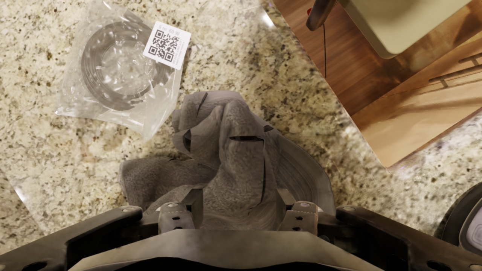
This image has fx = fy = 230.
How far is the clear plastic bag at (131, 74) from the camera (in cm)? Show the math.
Physical span ≈ 17.0 cm
Endpoints: (69, 53), (178, 90)
Span in pixels = √((178 - 69)² + (90 - 53)²) = 115 px
Distance = focal length × physical span / span in pixels = 230 × 17.0 / 115 = 34.0 cm
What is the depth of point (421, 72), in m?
1.004
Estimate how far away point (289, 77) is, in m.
0.332
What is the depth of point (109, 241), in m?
0.100
